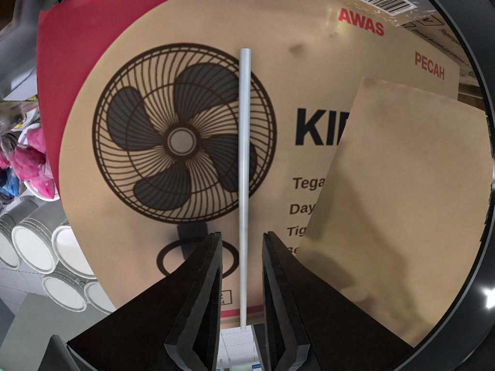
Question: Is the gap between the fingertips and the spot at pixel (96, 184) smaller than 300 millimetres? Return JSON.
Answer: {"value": true}

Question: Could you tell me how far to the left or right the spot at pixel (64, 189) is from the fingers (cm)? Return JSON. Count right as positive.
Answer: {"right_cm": -14.0}

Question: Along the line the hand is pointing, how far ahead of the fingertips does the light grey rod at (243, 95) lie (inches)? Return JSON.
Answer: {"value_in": 2.5}

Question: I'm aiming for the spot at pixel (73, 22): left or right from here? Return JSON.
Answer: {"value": "left"}

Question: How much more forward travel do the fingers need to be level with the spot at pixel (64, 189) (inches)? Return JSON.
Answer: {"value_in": 1.5}

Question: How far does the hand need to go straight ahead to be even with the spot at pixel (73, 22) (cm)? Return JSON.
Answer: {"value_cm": 5.3}

